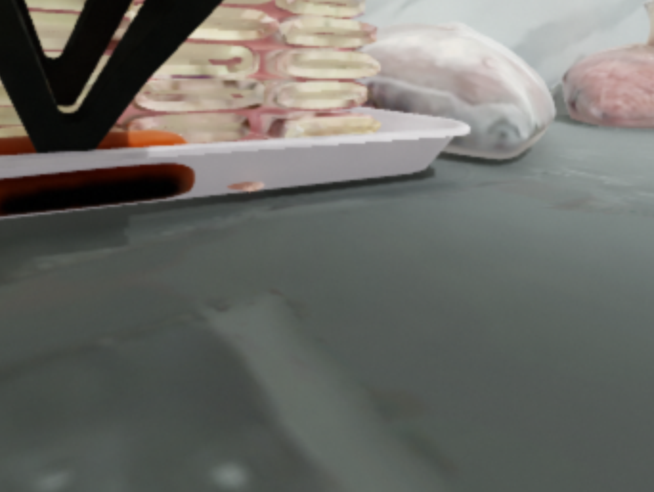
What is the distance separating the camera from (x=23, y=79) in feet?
0.37

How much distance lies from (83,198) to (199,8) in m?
0.07

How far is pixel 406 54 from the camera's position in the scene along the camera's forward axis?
0.32m

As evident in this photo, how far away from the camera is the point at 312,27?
21.9 cm

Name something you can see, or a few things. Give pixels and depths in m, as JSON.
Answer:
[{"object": "orange sausage", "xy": [71, 186], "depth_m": 0.145}]

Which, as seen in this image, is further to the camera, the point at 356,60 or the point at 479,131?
the point at 479,131

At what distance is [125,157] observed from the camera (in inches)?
5.75

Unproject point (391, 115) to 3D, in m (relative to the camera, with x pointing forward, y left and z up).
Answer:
(0.294, -0.034, 0.075)

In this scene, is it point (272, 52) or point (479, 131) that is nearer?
point (272, 52)

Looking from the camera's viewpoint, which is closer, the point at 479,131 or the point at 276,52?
the point at 276,52

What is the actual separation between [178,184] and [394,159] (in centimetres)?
10.3

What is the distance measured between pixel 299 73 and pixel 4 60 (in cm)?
13.3

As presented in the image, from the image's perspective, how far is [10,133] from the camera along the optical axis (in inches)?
6.04

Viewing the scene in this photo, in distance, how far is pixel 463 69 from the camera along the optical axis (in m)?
0.30

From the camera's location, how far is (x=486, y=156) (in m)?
0.30

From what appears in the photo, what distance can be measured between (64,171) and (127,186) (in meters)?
0.02

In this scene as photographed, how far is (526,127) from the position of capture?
0.28 m

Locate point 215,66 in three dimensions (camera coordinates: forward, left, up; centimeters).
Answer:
(20.1, 4.6, 7.5)
